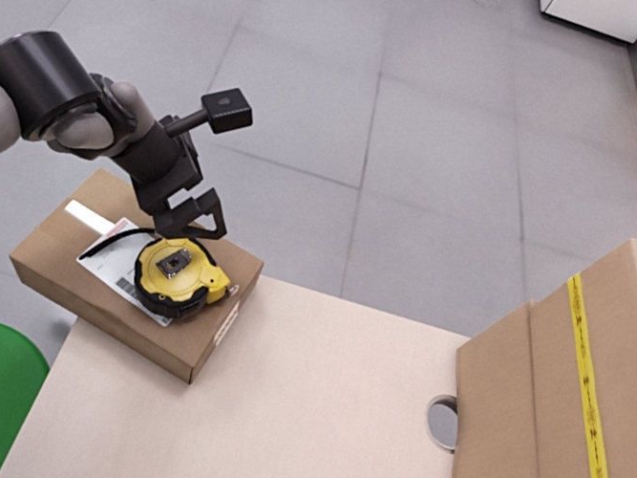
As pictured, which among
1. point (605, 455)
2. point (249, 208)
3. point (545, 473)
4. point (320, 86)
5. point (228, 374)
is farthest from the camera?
point (320, 86)

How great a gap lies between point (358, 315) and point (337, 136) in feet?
4.058

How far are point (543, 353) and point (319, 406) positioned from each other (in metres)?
0.270

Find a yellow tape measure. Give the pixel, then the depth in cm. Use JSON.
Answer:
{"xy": [175, 279], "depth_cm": 57.4}

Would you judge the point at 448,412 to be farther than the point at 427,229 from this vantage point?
No

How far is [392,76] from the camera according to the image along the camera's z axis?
210.5 centimetres

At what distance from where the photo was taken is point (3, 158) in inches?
59.75

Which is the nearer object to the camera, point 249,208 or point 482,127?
point 249,208

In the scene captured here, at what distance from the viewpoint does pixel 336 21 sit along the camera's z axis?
7.186 ft

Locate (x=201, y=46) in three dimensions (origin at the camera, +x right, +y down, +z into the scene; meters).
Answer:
(-0.440, -0.721, 1.926)

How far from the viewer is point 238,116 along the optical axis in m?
0.507

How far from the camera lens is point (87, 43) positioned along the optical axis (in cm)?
180.0

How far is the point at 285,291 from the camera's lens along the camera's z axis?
2.369 ft

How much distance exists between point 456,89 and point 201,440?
1.903 m

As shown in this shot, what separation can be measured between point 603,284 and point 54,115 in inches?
18.25

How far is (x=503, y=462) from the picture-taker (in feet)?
1.854

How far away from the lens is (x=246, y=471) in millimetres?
608

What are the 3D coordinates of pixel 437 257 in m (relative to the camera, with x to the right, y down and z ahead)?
(0.385, 0.057, 1.726)
